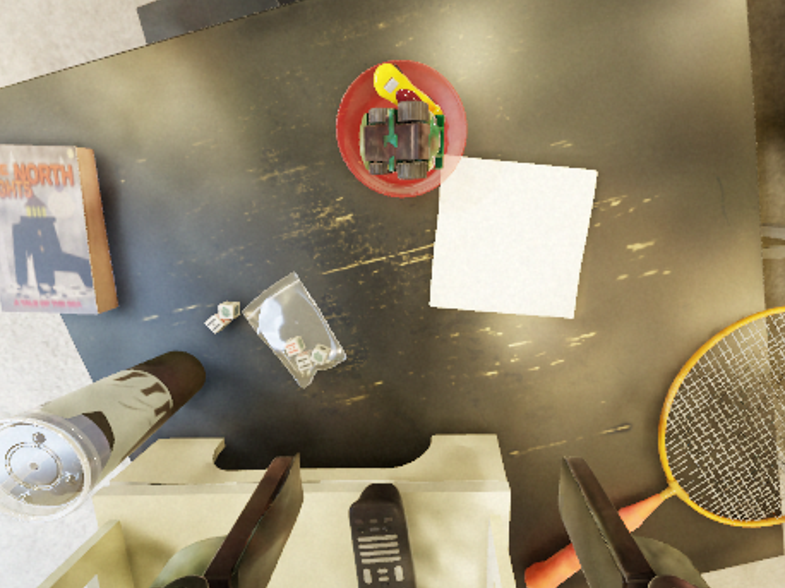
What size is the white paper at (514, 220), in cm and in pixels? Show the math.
True size ≈ 16.6 cm
Opposite edges: (505, 313), (520, 163)
Apparent size = √((520 - 505)² + (313 - 163)²) = 151 px
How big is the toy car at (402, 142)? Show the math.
True size ≈ 6.6 cm
Opposite edges: (402, 101), (402, 179)
Apparent size = 179 - 101 = 78 px
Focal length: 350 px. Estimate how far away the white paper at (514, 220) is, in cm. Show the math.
Depth = focal length × true size / apparent size = 350 × 16.6 / 151 = 38.5 cm
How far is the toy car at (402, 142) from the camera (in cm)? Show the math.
Depth = focal length × true size / apparent size = 350 × 6.6 / 78 = 29.6 cm
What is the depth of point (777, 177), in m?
0.768
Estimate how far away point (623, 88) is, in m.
0.357
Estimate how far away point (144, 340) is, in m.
0.403
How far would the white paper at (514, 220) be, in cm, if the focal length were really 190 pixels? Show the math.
Depth = focal length × true size / apparent size = 190 × 16.6 / 151 = 20.9 cm
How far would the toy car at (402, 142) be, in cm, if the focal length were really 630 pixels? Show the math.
Depth = focal length × true size / apparent size = 630 × 6.6 / 78 = 53.3 cm
